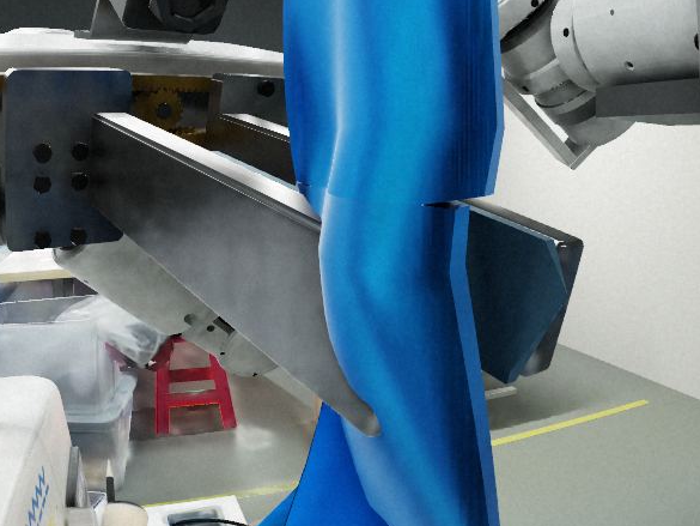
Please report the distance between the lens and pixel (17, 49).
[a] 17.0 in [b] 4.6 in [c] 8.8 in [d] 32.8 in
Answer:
b
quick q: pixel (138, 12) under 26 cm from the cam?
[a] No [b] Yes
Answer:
b
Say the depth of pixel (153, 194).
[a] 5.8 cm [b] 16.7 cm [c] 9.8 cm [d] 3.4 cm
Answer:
c
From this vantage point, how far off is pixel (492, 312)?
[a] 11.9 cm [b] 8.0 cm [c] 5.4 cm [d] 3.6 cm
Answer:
b
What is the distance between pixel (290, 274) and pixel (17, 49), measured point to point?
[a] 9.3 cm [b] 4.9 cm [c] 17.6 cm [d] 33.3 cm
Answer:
a
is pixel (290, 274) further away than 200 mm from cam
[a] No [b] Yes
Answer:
a
